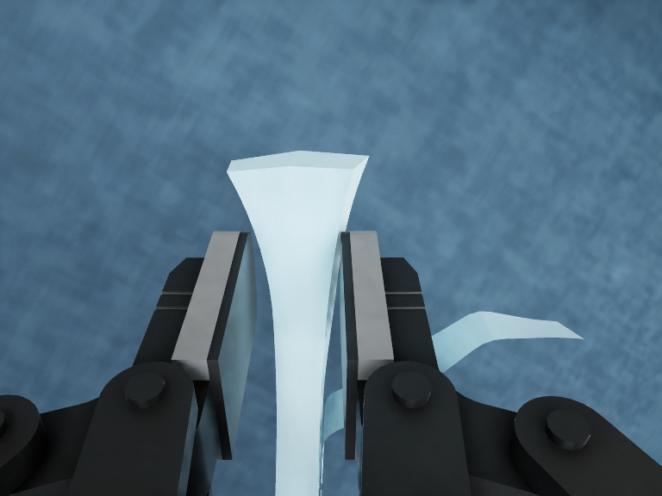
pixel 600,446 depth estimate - 7.1cm
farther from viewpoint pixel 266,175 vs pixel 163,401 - Pixel 266,175
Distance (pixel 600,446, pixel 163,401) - 5.4cm
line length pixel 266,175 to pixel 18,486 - 6.2cm
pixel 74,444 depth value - 7.7cm
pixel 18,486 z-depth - 7.2cm
